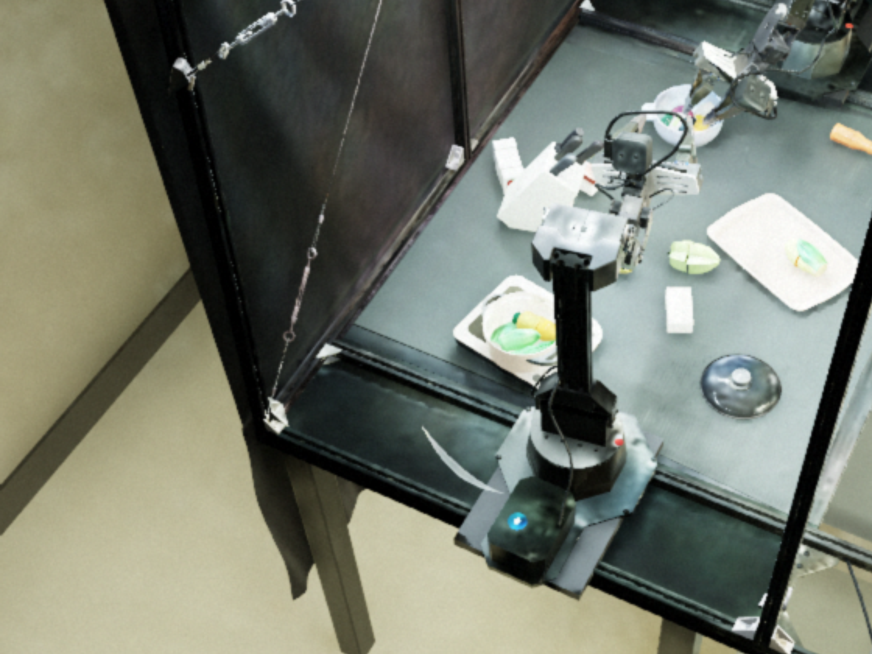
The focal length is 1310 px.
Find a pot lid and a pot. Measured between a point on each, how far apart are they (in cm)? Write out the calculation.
Pot lid: pixel (738, 399), depth ≈ 186.3 cm
Pot: pixel (511, 302), depth ≈ 190.2 cm
Offset in the image plane ≈ 35.2 cm
Depth offset = 190.2 - 186.3 = 3.9 cm
Distance = sqrt(offset in the image plane^2 + depth offset^2) = sqrt(35.2^2 + 3.9^2) = 35.4 cm
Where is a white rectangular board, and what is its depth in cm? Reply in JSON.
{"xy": [751, 228], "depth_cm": 207.9}
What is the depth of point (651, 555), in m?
1.731
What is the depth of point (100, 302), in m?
2.708
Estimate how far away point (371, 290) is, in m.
2.005
